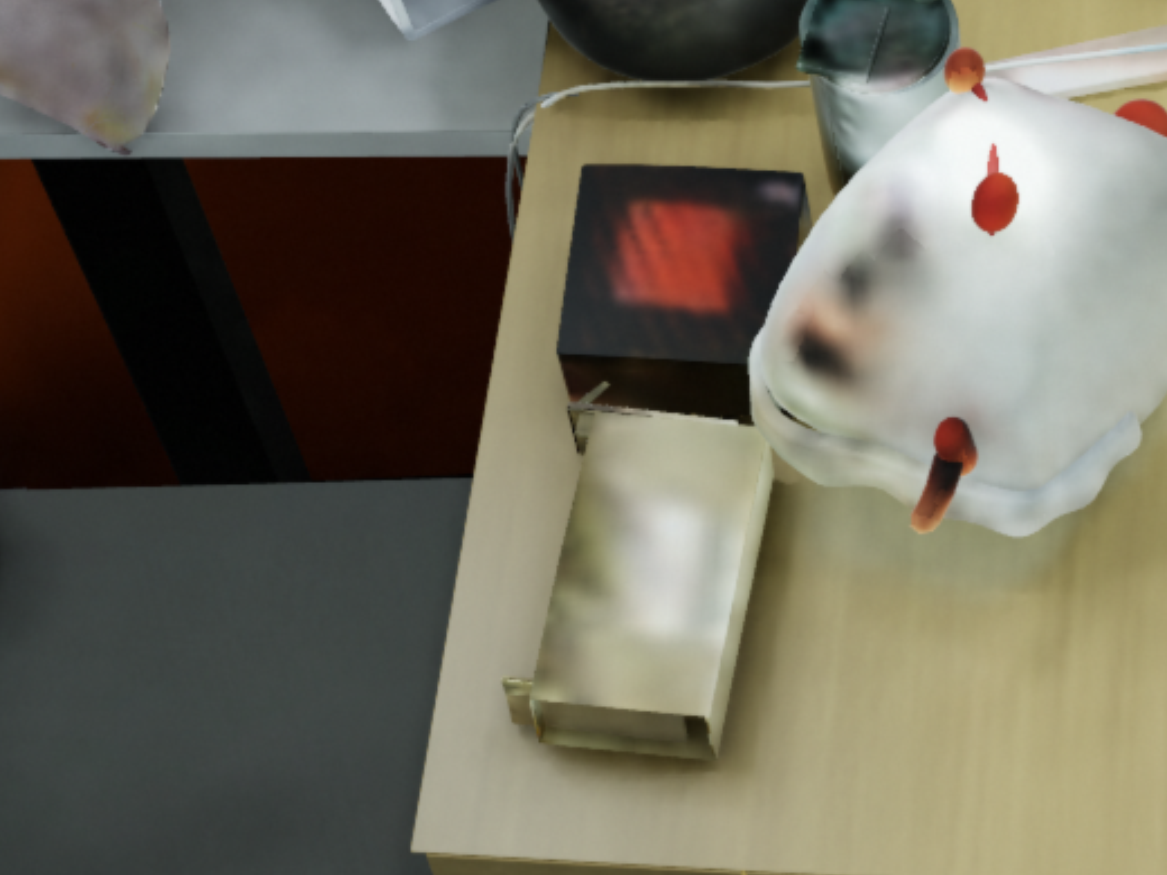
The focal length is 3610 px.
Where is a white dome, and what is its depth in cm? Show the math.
Position in the image: (1037, 366)
Edge pixels: (894, 497), (1090, 105)
Span in the image = sqrt((1090 - 894)^2 + (497 - 105)^2) = 438 px
True span ≈ 20.8 cm
Distance = focal length * true span / span in the image = 3610 * 20.8 / 438 = 171.4 cm
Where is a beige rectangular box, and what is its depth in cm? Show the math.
Position in the image: (681, 620)
Edge pixels: (603, 748), (670, 412)
Span in the image = sqrt((670 - 603)^2 + (748 - 412)^2) = 343 px
True span ≈ 16.8 cm
Distance = focal length * true span / span in the image = 3610 * 16.8 / 343 = 176.8 cm
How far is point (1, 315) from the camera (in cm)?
284.0
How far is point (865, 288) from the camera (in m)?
1.648
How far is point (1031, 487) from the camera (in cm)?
171.1
